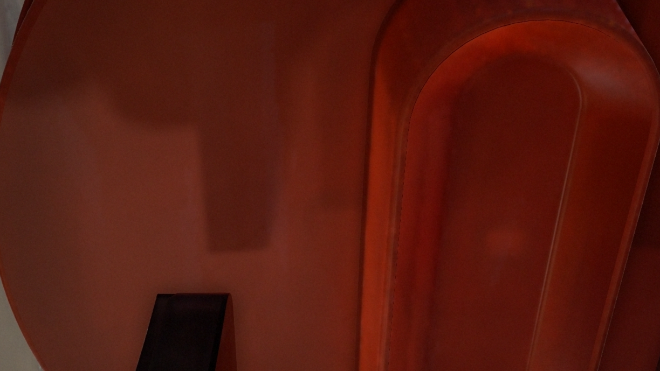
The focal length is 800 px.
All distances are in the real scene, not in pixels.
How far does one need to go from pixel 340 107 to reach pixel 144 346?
34 mm

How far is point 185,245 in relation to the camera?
0.327ft

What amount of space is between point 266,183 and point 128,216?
0.017 m

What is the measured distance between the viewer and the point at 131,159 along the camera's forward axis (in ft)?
0.302

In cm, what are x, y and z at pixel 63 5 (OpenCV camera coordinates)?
(-2.7, -1.8, 8.1)

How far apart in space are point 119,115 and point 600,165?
0.051 m

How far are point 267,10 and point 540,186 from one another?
3.4 cm

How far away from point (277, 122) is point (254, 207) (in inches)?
0.48

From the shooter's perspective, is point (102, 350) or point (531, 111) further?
point (102, 350)

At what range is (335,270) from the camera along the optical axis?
103 mm

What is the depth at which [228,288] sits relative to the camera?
10.4 centimetres

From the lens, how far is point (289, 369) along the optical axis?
0.365 ft

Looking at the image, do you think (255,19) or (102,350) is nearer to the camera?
(255,19)

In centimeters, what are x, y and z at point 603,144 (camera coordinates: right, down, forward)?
(2.7, -0.4, 7.9)

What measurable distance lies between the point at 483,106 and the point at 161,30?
34 millimetres

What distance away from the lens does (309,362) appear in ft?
0.363

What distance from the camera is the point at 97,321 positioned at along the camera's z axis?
104 mm

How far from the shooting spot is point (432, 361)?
0.096 metres

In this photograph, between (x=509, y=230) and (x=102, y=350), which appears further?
(x=102, y=350)

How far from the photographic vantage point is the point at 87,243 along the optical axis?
3.84 inches

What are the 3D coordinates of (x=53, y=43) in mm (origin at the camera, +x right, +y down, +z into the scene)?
(-29, -15, 83)
